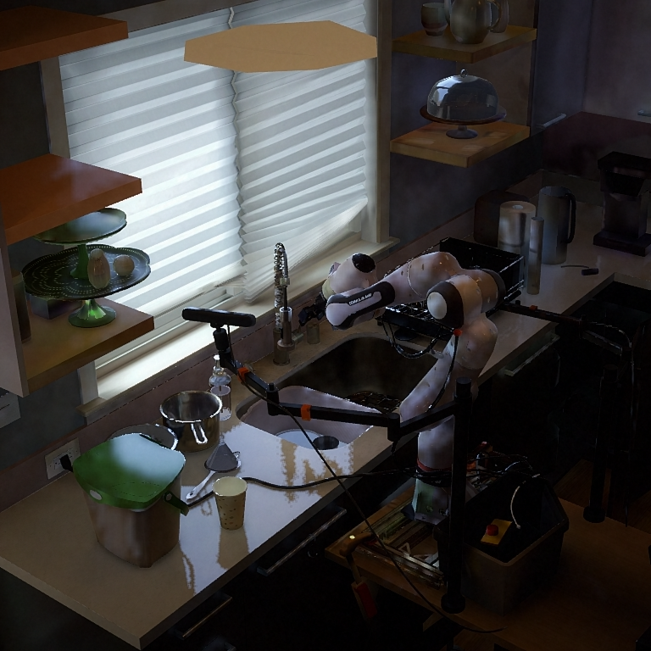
What's the z-distance of the point at (372, 290) from the camera? I need it in cm. A rough figure will do. Spell it out. -> Two hundred ninety-six centimetres.
what is distance of the compost bin located at (119, 500) to the camera
I need it in cm. A rough figure will do. Spell it out. -> Two hundred sixty-two centimetres.
Between the paper cup located at (225, 492) and the coffee maker located at (629, 229), which is further from where the shot was taken? -> The coffee maker.
Please determine whether the point at (152, 91) is closer to the camera than the point at (45, 17). Reply YES or NO. -> NO.
i need the depth for the faucet located at (285, 331)
I need it in cm. A rough figure will do. Spell it out. -> Three hundred thirty-four centimetres.
How far does the point at (207, 420) lie from the point of view of this shot? I need it in cm. A rough figure will do. Spell it out. -> Three hundred fifteen centimetres.
How do the point at (189, 558) and the point at (373, 480) compare, which is closer to the camera? -> The point at (189, 558).
